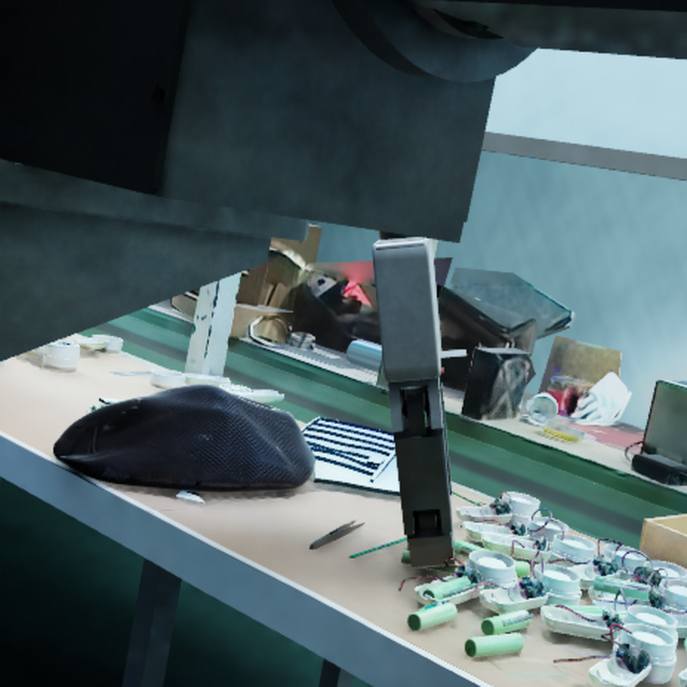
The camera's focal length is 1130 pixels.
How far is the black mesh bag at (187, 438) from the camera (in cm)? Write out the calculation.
True size ≈ 26.1 cm
Opposite edges: (58, 438), (304, 438)
Size in pixels = 304 - 58 = 246 px
Depth = focal length × true size / size in pixels = 1130 × 26.1 / 246 = 119.9 cm
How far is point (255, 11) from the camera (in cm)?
40.2
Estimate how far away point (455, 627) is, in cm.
89.0
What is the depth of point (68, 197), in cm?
45.4
